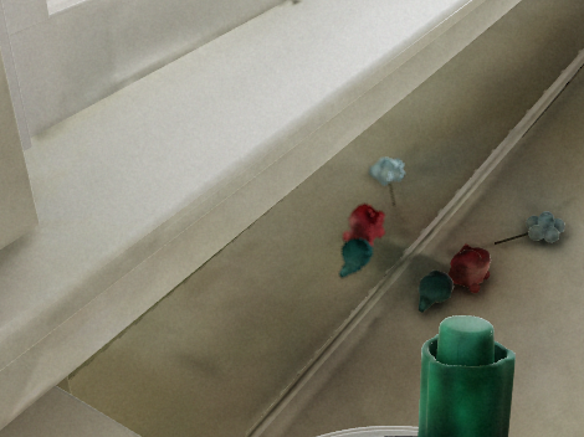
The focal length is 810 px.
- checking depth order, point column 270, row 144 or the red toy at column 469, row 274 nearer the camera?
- point column 270, row 144
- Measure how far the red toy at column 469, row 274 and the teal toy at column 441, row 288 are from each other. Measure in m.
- 0.034m
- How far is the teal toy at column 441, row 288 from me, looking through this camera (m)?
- 0.680m
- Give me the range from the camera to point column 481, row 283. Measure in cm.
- 71.9cm
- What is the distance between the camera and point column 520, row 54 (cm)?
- 80.7cm
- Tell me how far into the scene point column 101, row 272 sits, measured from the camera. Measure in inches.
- 11.3in
